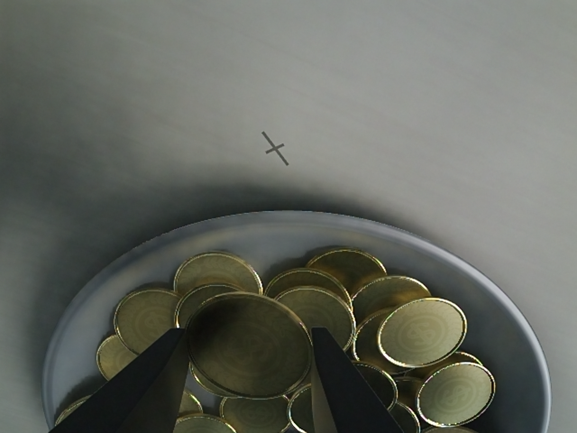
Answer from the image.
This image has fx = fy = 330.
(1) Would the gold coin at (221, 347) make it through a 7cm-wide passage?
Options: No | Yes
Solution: Yes
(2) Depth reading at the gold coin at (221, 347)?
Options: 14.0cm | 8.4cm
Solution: 8.4cm
